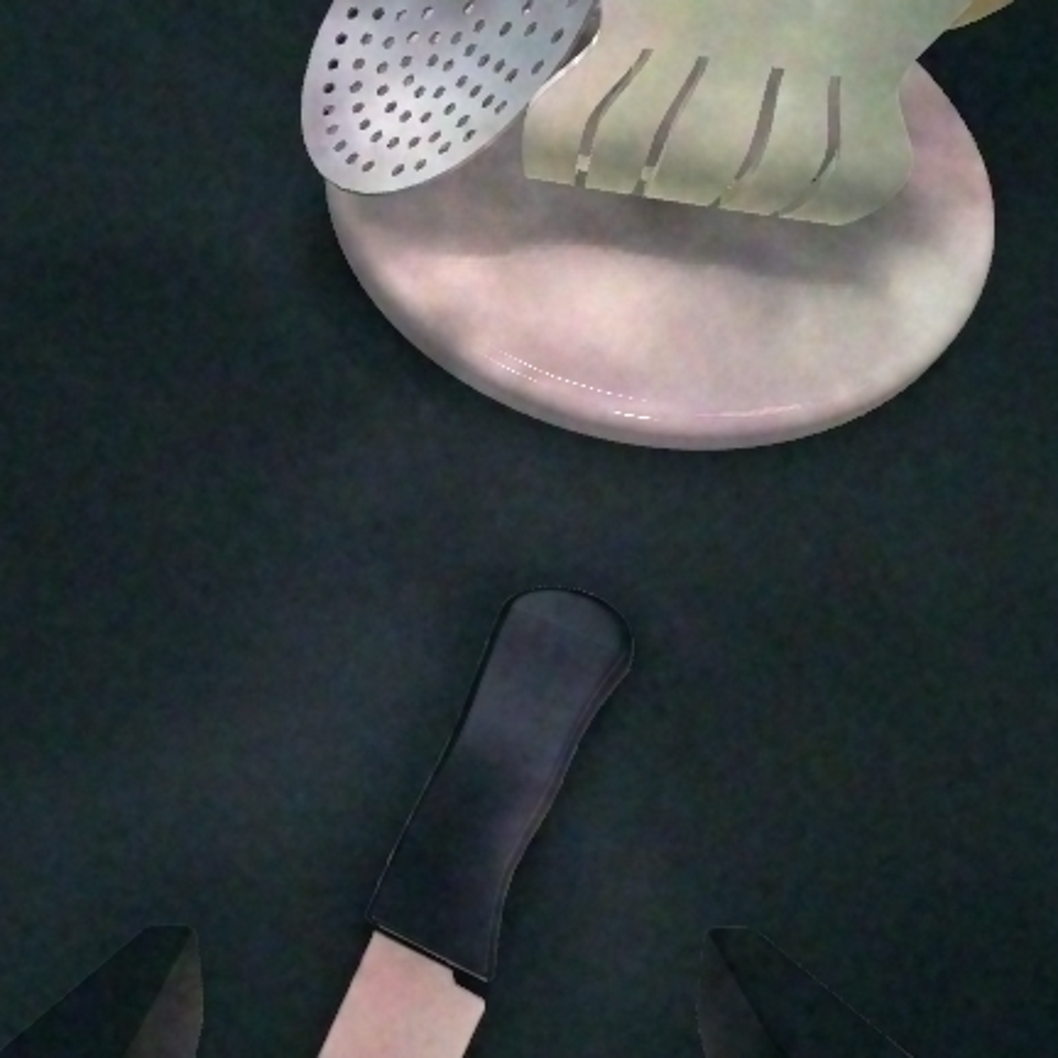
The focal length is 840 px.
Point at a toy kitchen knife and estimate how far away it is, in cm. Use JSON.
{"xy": [544, 677], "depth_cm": 12.1}
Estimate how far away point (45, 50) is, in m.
0.19
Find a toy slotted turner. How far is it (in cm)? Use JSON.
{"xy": [880, 148], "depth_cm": 11.2}
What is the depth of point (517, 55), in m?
0.13
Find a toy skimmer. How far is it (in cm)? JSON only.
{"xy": [495, 15], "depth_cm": 13.5}
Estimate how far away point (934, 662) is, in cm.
13.6
